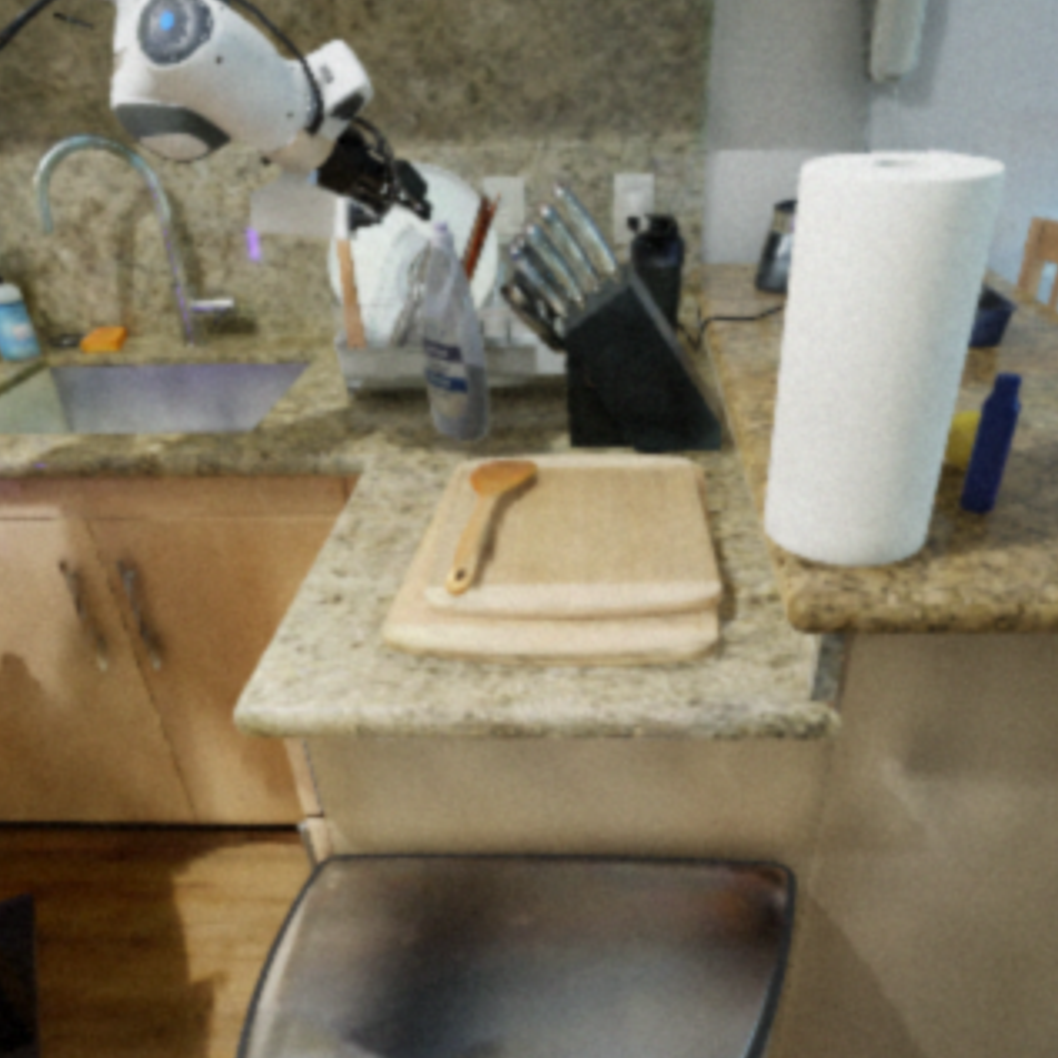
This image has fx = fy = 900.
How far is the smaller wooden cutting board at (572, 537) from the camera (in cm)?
95.7
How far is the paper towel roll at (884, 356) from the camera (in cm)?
64.5
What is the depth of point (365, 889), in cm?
87.6
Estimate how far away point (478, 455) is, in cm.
123.5
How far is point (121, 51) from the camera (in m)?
0.84
